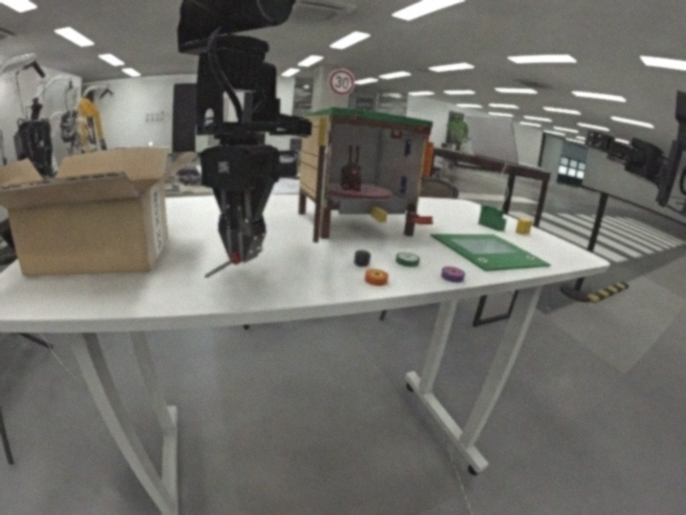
Q1. What's the camera depth reading for the panel at <481, 250> (centimeters)?
A1. 57.0

Q2. Is the rabbit at <349, 171> in excess of 30 cm from the lens? (Y/N)
A2. Y.

Q3. Which has the larger distance to the camera, the cardboard box at <92, 206> or the point at <235, 332>?
A3. point at <235, 332>

Q4. What depth does the camera see the point at <101, 489> at (centimeters)?
A4. 65.7

Q5. I want to know how far the panel at <481, 250> is from the cardboard box at <92, 206>. Give it in centimeters.
A5. 61.6

